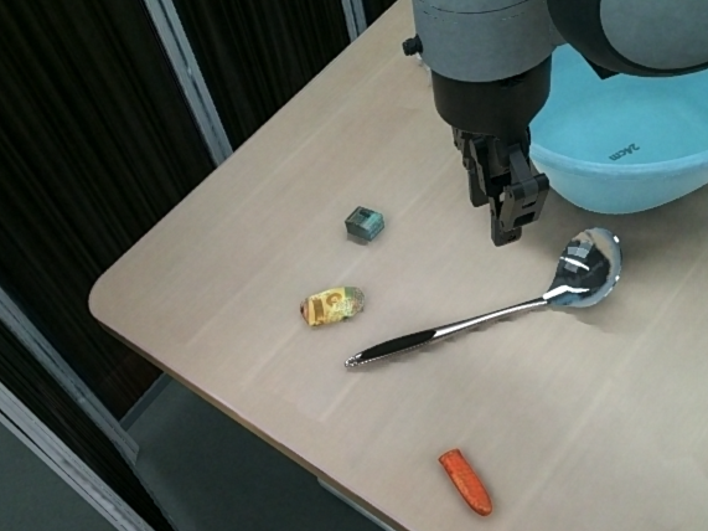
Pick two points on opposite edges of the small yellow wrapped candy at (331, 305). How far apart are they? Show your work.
Real size ≈ 6.6 cm
Endpoints: (301, 313), (364, 297)
Apparent size = sqrt((364 - 301)^2 + (313 - 297)^2) = 65 px
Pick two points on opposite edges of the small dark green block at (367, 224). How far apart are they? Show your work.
Real size ≈ 3.8 cm
Endpoints: (348, 217), (381, 230)
Apparent size = sqrt((381 - 348)^2 + (230 - 217)^2) = 35 px
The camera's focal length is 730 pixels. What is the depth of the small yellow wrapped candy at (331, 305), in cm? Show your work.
Distance from the camera = focal length * real size / apparent size = 730 * 6.6 / 65 = 74.1 cm
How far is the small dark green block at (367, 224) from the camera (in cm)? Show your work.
Distance from the camera = focal length * real size / apparent size = 730 * 3.8 / 35 = 79.3 cm
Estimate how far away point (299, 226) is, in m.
0.827
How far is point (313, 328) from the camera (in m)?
0.734
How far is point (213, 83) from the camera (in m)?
1.360
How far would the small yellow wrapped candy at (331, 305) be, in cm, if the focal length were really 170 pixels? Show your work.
Distance from the camera = focal length * real size / apparent size = 170 * 6.6 / 65 = 17.3 cm
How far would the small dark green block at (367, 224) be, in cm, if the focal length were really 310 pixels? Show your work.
Distance from the camera = focal length * real size / apparent size = 310 * 3.8 / 35 = 33.7 cm
